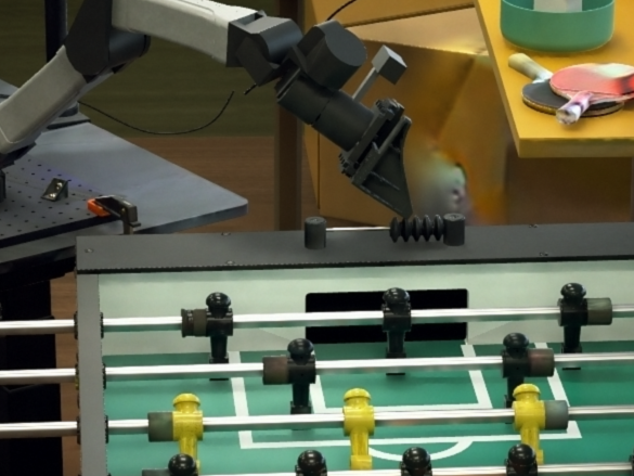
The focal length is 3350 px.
Say the depth of the teal bowl @ column 570, row 34. In meters, please. Digits only.
5.01
distance from camera to the foosball stick @ column 508, row 361? In meters, please. Digits only.
3.74
What depth does the camera see point column 591, row 341 at? In meters, please. Digits only.
4.02
What's the distance to point column 313, row 33 from the camera position? In meters, please. Digits only.
3.89
How far into the scene is point column 483, row 230, counting from the camera? In meters, please. Digits only.
4.05
How far away from the viewer does point column 292, row 363 sit? In meters, please. Digits only.
3.72
Point column 39, row 329 — depth? In meters, please. Digits only.
3.85
